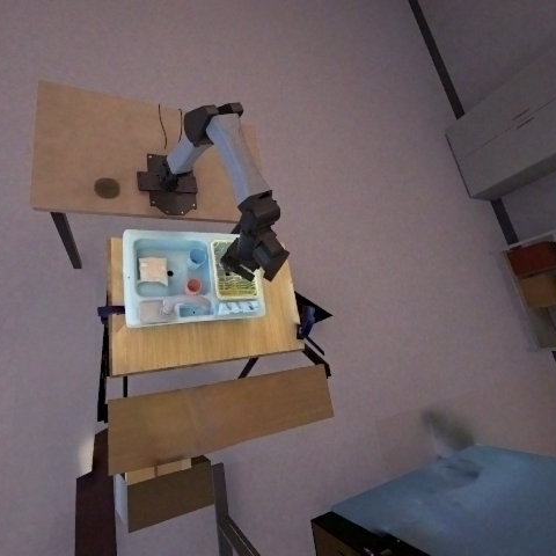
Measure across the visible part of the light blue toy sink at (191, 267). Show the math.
Actual size ≈ 26.6 cm
Opposite edges: (189, 231), (196, 321)
Apparent size = √((196 − 189)² + (321 − 231)²) = 90 px
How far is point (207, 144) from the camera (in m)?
0.725
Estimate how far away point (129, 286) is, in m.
0.746
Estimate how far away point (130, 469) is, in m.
0.635
